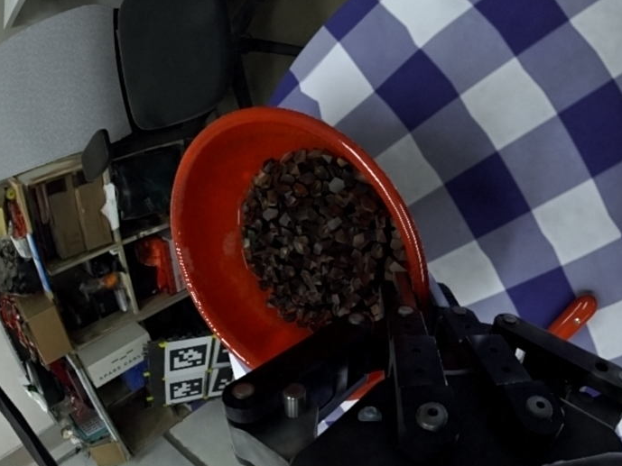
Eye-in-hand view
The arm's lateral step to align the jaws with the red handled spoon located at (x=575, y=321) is 0.118 meters right.
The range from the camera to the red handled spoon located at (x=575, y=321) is 0.180 meters.
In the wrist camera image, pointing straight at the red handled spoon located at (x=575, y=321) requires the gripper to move down.
